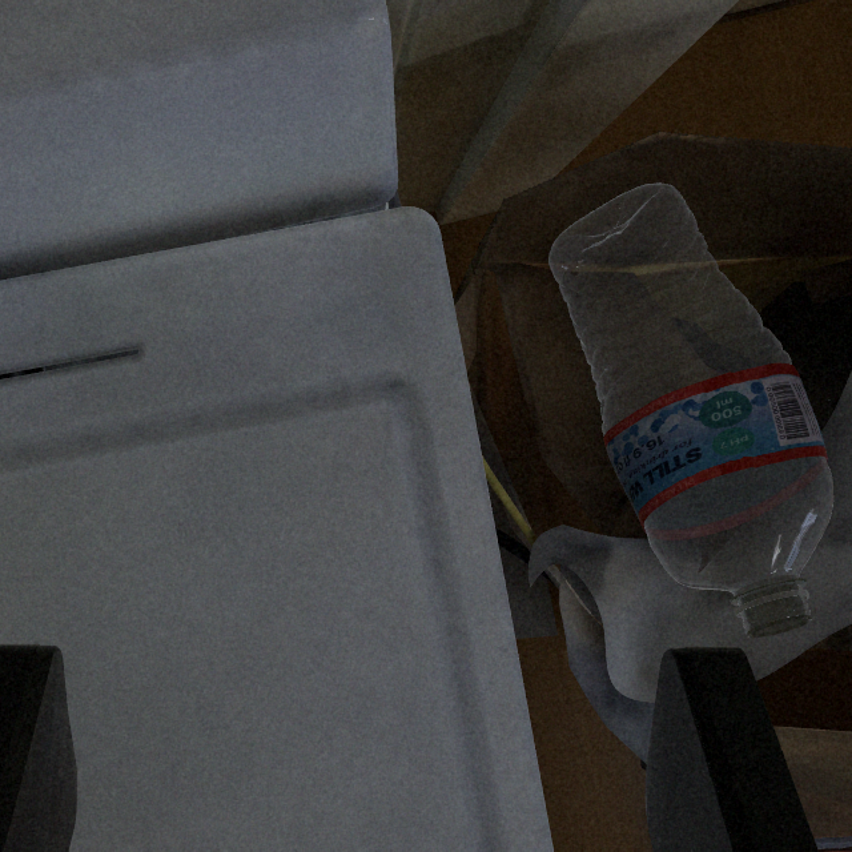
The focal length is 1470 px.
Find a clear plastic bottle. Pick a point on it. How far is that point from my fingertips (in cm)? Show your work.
Where the fingertips would meet: at (362, 687), depth: about 14.4 cm
Clear plastic bottle: at (660, 310), depth: about 60.5 cm
Ahead = object depth - fingertip depth = 60.5 - 14.4 = 46.1 cm
Right of the fingertips: about 12.9 cm
Down from the fingertips: about -7.3 cm
Straight-line distance = sqrt(ahead^2 + right^2 + down^2) = sqrt(46.1^2 + 12.9^2 + (-7.3)^2) = 48.4 cm
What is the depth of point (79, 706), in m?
0.457
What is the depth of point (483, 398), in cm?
68.4
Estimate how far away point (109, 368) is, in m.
0.458
